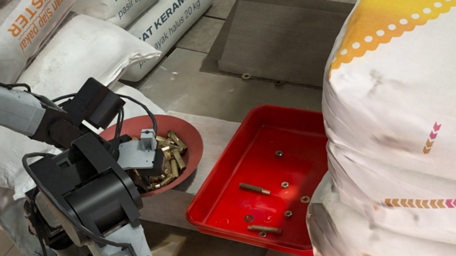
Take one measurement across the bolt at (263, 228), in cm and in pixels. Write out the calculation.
Actual size ≈ 6.1 cm
Edges: (247, 227), (282, 231)
Apparent size = √((282 - 247)² + (231 - 227)²) = 35 px
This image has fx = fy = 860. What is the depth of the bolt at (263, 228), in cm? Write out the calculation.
Distance from the camera = focal length · actual size / apparent size = 860 · 6.1 / 35 = 149.9 cm
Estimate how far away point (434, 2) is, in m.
1.138
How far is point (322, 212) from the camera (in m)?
1.257
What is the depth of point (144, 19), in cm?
195.1
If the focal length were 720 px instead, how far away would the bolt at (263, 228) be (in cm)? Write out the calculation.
Distance from the camera = focal length · actual size / apparent size = 720 · 6.1 / 35 = 125.5 cm
